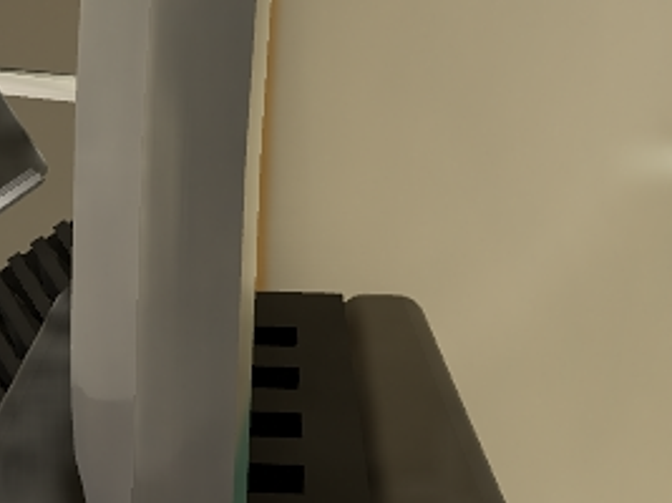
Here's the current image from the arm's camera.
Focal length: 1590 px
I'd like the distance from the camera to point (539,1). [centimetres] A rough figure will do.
11 cm
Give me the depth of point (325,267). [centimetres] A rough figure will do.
8 cm
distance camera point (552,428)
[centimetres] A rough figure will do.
13 cm
